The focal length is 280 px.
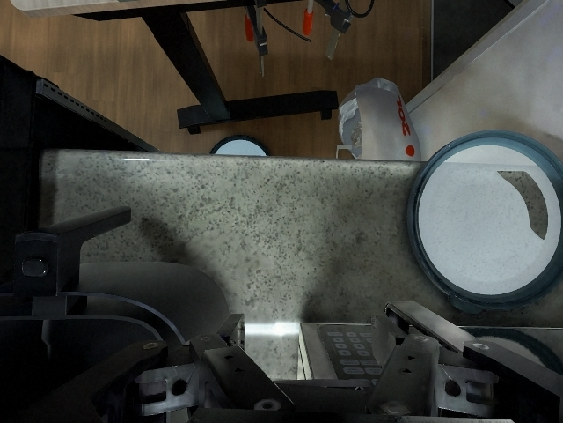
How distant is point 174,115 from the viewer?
126.1cm

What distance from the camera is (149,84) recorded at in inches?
49.75

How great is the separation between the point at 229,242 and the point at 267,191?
9.0 centimetres

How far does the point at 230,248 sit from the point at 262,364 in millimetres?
168

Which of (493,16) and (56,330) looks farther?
(493,16)

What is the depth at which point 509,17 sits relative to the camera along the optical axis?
64.5cm

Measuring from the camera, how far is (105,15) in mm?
521

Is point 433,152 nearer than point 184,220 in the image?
No

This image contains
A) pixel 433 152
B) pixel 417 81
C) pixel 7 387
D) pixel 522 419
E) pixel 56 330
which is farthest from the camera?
pixel 417 81

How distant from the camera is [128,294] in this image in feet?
0.791

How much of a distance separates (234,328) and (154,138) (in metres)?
1.311

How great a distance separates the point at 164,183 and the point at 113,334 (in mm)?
205

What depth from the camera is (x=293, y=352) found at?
0.392 meters

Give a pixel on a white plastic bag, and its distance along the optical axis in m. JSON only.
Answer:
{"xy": [389, 135], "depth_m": 0.985}

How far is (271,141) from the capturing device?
126.6 centimetres

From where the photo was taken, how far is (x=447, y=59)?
1.287 metres

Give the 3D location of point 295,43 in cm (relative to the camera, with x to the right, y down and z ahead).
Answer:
(6.6, -77.4, 128.0)

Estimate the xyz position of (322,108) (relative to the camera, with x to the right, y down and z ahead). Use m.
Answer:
(0.179, -0.443, 1.191)

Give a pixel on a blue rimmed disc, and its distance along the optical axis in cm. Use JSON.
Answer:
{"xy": [515, 270], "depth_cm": 40.0}
